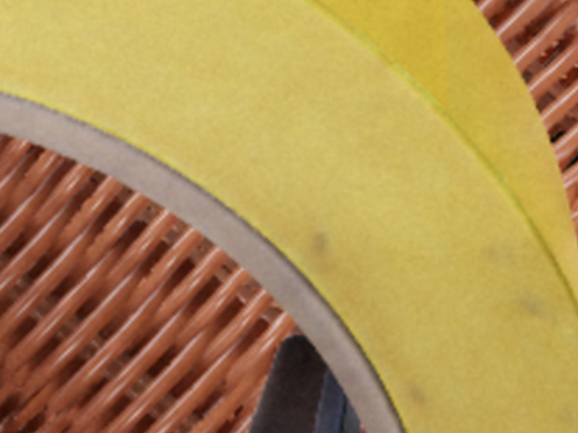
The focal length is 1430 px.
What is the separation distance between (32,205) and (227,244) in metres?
0.150

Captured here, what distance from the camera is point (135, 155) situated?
0.307ft

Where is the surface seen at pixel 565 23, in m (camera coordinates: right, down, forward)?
(0.044, -0.031, 0.226)

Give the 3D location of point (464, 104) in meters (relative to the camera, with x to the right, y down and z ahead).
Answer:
(0.012, -0.008, 0.097)

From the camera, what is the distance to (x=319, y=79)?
0.091m

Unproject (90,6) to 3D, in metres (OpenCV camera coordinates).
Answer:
(-0.012, -0.013, 0.090)

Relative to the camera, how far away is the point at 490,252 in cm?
9.4

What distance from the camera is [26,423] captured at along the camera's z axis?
0.250m

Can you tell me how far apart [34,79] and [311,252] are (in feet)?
0.069

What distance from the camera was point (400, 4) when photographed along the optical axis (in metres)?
0.105

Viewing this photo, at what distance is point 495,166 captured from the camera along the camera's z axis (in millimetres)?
93

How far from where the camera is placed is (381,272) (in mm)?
95

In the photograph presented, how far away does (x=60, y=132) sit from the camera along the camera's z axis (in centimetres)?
9.4

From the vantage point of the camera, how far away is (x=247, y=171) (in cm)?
9.3
